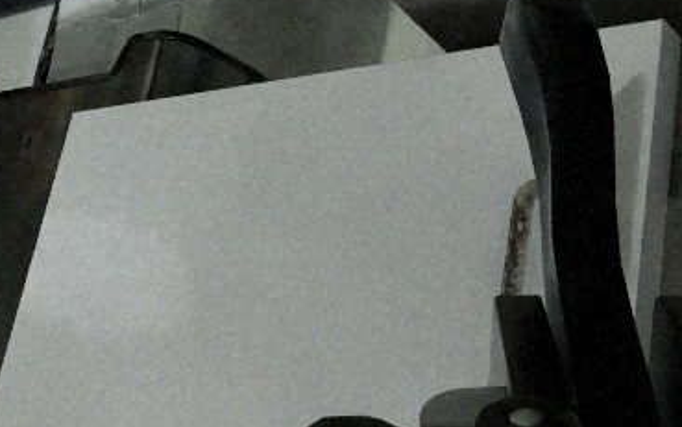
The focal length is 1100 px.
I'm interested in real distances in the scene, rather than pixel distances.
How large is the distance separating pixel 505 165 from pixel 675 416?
1.029 ft

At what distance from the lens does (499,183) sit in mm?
462

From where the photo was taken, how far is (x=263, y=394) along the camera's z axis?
509 millimetres

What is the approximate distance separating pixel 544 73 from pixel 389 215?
1.082 feet

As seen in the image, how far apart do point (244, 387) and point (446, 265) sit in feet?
0.390

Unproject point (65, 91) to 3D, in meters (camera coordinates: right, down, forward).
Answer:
(-0.241, -0.107, 0.953)

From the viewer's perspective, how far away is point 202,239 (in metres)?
0.571

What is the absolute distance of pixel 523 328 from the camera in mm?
154

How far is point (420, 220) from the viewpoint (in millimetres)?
483

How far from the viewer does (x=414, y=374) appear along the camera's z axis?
0.459 meters

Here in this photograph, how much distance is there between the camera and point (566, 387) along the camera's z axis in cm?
13.8

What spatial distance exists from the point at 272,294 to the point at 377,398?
0.086m

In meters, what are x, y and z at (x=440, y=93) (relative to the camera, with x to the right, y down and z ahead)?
(0.046, -0.055, 0.500)

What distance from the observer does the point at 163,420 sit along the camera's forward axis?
54.5 centimetres

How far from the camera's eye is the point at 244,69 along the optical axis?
3.039ft

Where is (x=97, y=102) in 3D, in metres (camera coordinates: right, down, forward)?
(-0.205, -0.093, 0.917)
